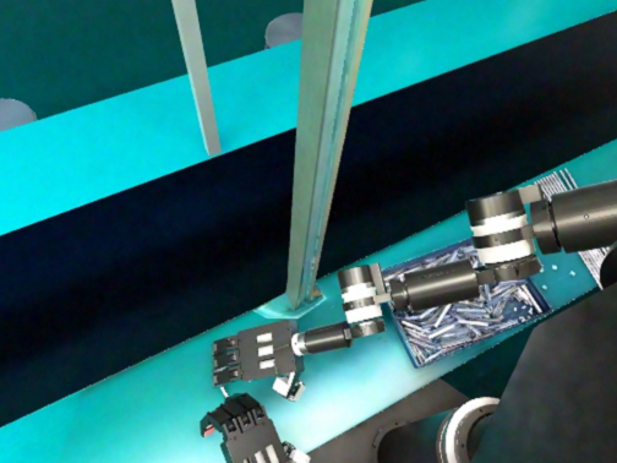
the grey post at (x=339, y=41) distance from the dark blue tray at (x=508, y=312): 3.4 feet
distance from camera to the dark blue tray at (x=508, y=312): 4.1 feet
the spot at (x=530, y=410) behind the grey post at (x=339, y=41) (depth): 0.3 feet
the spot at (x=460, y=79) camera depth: 5.4 feet
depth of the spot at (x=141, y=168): 4.5 feet
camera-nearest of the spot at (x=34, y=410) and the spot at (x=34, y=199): the spot at (x=34, y=410)
